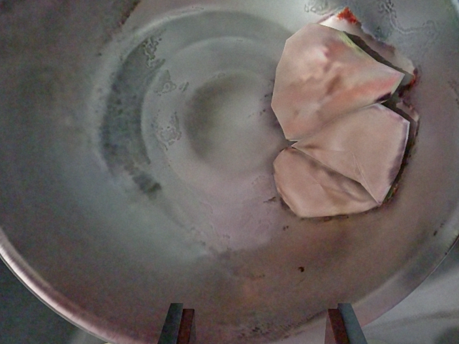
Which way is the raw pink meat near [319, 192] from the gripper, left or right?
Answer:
I'm going with right.
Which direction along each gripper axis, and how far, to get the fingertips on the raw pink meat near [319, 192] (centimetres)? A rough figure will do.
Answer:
The gripper should go 5cm to the right, 5cm down and 19cm forward.
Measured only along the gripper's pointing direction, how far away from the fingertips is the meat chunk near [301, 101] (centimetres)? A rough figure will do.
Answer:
About 21cm, forward only.
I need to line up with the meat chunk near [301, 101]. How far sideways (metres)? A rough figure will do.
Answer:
Best guess: 0.04m to the right.
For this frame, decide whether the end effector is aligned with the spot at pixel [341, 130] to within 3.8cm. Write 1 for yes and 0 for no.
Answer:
0
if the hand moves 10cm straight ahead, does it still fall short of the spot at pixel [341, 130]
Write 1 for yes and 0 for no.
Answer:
1
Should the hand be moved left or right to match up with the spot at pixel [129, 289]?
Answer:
That's left.
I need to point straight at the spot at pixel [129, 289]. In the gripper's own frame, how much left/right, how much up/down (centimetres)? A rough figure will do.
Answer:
Aligning the claw with the spot at pixel [129, 289] in the gripper frame takes 7cm to the left and 7cm down.
